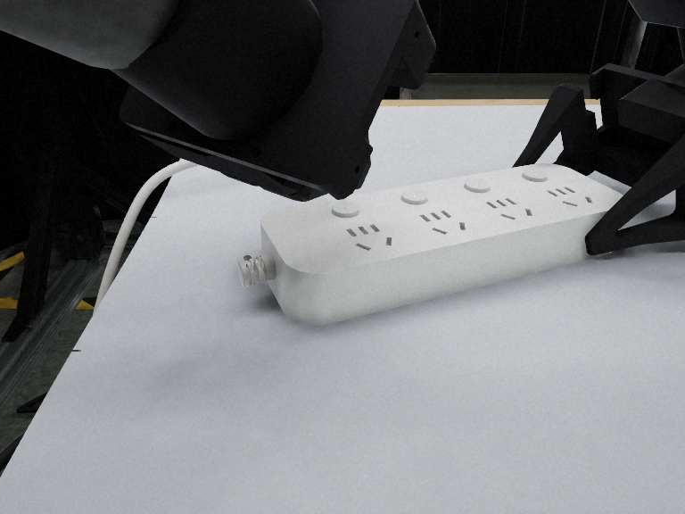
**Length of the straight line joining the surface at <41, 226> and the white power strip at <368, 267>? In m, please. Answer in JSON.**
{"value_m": 1.185}

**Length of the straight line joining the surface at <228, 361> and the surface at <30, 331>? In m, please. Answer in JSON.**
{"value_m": 1.117}

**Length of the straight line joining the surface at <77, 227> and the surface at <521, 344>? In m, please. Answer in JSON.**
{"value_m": 1.412}

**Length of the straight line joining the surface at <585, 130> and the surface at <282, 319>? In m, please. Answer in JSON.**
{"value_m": 0.244}

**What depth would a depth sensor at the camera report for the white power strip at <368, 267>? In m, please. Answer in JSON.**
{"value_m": 0.236}

